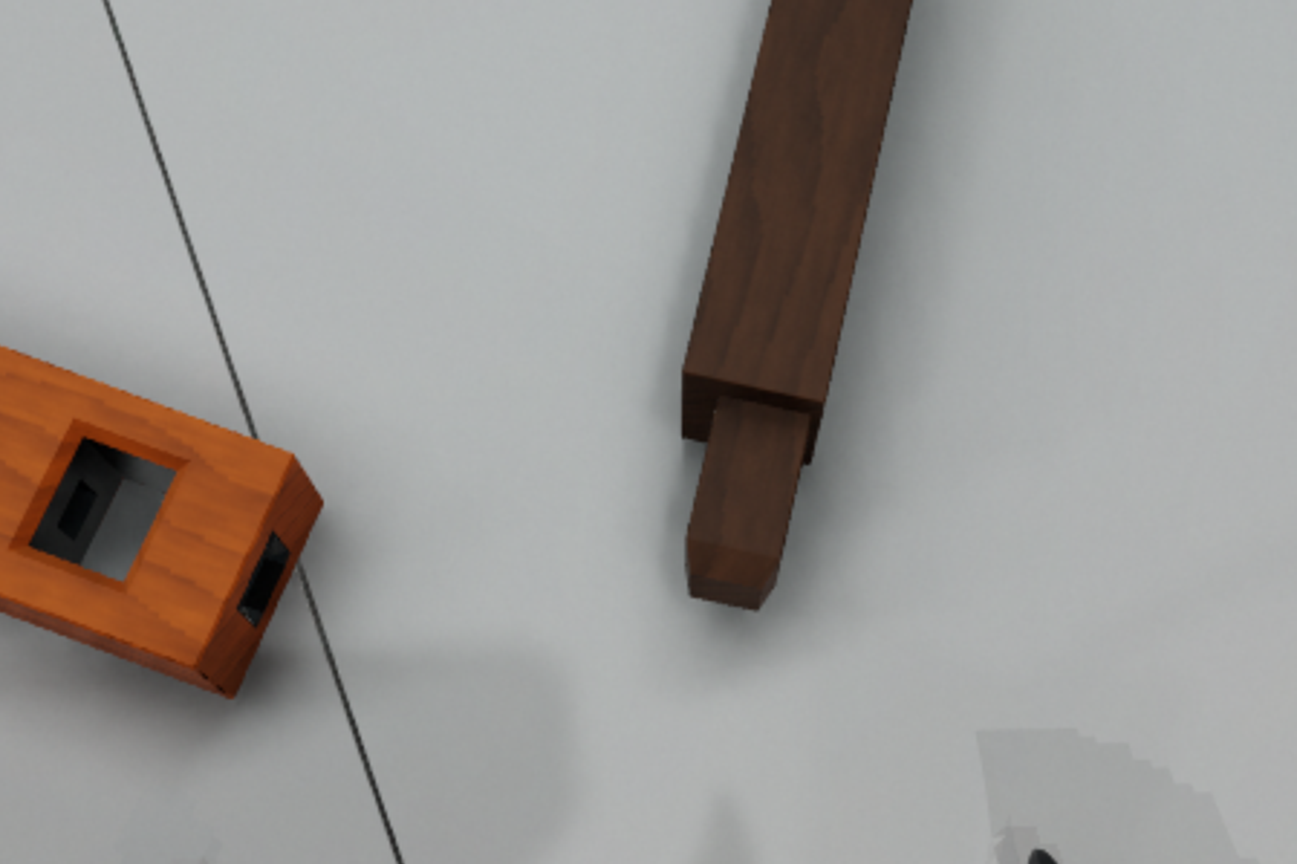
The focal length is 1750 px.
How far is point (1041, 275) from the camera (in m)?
0.204
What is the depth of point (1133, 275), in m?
0.205
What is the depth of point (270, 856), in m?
0.184
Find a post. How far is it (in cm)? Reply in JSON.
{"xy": [830, 50], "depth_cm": 18.8}
